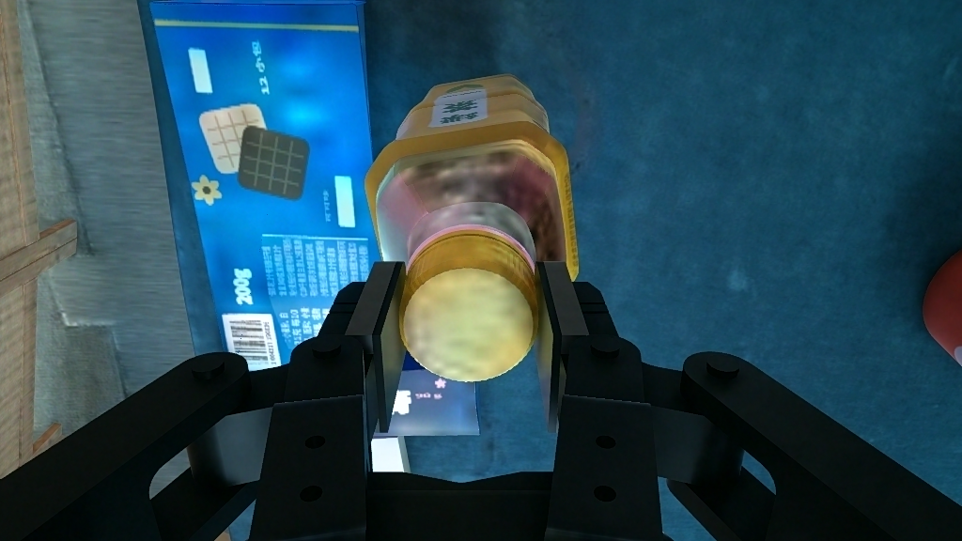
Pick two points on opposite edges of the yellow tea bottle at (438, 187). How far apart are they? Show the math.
Actual size ≈ 6.0 cm
Endpoints: (366, 195), (569, 174)
Apparent size = sqrt((569 - 366)^2 + (195 - 174)^2) = 204 px
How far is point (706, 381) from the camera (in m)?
0.101
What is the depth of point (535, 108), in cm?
23.4
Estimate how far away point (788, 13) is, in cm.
34.4
